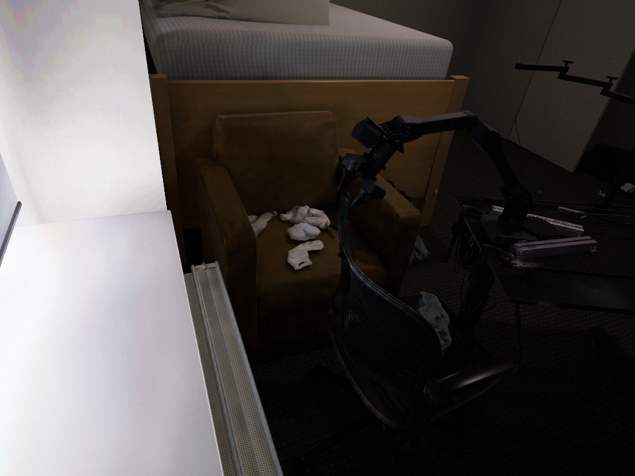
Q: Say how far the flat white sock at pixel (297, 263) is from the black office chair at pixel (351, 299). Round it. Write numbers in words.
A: forty-eight centimetres
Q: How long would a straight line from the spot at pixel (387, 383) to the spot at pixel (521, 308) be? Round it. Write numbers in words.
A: one hundred forty-seven centimetres
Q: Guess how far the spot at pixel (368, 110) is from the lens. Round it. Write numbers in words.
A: two hundred twelve centimetres
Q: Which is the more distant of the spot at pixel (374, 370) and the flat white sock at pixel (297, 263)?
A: the flat white sock at pixel (297, 263)
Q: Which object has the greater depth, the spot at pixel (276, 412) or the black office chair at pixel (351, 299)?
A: the spot at pixel (276, 412)
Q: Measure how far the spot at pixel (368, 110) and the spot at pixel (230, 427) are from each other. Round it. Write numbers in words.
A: one hundred seventy-two centimetres
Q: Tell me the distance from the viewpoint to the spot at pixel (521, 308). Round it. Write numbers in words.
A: two hundred twenty centimetres
